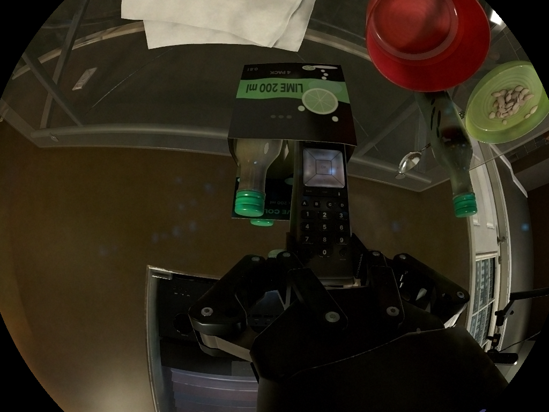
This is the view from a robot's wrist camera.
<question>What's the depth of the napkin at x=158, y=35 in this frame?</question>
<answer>About 13.3 cm.</answer>
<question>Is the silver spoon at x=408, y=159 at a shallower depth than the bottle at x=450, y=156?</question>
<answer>No.</answer>
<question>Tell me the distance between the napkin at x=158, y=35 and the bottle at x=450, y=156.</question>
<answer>About 31.9 cm.</answer>
